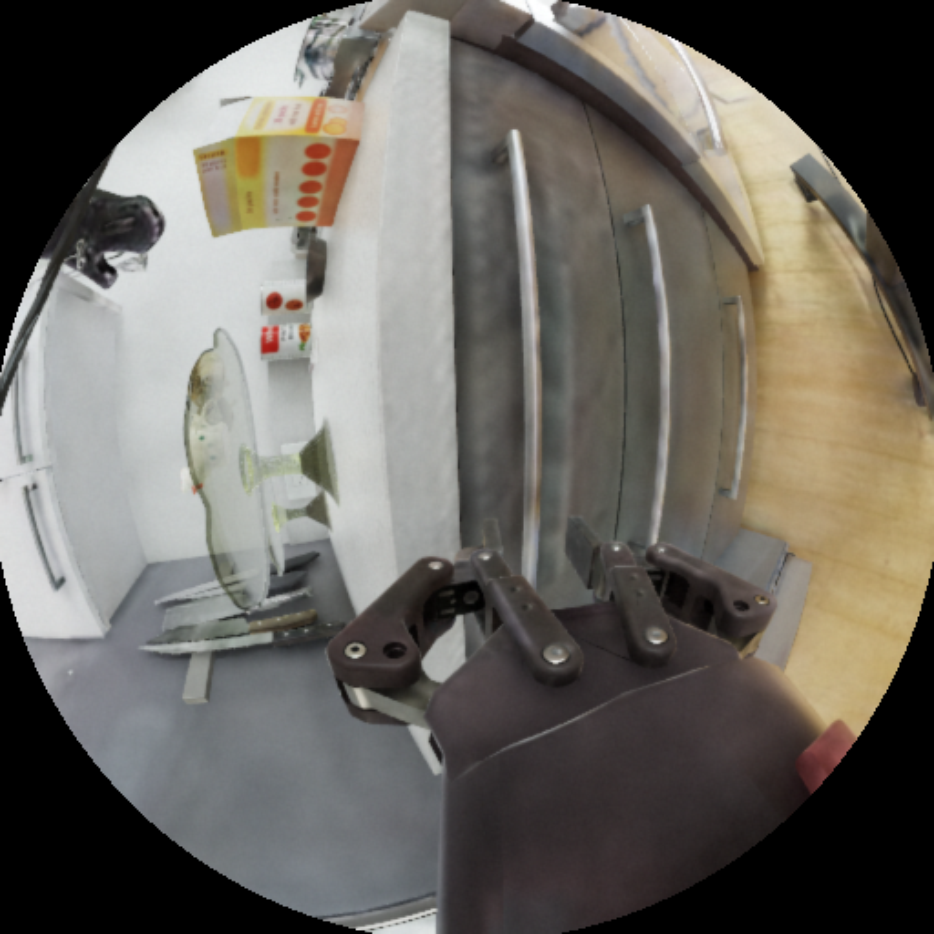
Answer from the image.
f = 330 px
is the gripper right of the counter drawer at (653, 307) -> No.
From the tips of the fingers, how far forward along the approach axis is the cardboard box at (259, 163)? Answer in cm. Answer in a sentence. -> The axial distance from the jaws to the cardboard box at (259, 163) is 4.4 cm.
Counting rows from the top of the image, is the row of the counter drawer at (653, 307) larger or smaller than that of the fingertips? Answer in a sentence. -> The row number is smaller for the counter drawer at (653, 307).
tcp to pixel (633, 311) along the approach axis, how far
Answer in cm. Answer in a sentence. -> The along-axis distance from the fingertips to pixel (633, 311) works out to 11.6 cm.
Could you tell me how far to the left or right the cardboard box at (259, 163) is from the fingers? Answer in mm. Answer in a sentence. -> Laterally, the cardboard box at (259, 163) lies away from the gripper tips by 203 mm to the left.
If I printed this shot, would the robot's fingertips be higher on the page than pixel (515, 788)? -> Yes.
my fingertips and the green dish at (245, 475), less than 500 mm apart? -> Yes.
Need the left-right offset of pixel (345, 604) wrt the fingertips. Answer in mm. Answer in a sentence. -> Laterally, pixel (345, 604) lies away from the gripper tips by 235 mm to the left.
